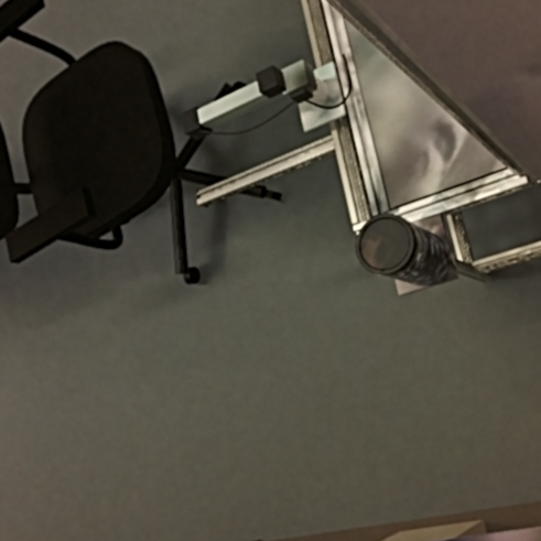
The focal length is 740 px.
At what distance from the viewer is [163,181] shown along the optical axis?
1852mm

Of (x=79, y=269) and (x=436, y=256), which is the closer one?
(x=436, y=256)

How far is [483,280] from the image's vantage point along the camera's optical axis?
1.86m

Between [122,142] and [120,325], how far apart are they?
30.55 inches

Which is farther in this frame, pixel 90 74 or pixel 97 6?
pixel 97 6

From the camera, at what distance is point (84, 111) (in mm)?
1989

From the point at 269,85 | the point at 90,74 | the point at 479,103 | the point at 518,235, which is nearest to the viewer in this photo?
the point at 479,103

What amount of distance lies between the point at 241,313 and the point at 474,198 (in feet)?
3.99

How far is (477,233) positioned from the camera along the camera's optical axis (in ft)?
6.17

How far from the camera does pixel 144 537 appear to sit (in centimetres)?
232.5

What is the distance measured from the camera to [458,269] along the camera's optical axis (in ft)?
5.35

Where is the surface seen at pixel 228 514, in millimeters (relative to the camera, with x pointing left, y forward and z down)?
(121, 2175, 708)

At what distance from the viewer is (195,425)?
2.27 meters

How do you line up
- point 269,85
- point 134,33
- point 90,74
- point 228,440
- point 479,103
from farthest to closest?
point 134,33
point 228,440
point 90,74
point 269,85
point 479,103

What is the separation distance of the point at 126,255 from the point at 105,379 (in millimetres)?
418

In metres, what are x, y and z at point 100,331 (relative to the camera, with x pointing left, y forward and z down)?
(0.570, 2.519, 0.204)

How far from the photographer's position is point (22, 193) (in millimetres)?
2096

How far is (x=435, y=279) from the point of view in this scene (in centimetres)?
110.4

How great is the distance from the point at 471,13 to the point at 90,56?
1.62 metres

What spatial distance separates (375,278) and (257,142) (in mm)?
584

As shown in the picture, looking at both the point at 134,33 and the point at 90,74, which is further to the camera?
the point at 134,33

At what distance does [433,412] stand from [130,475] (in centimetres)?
103.2

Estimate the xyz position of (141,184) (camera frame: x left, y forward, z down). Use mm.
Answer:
(320, 1852, -214)
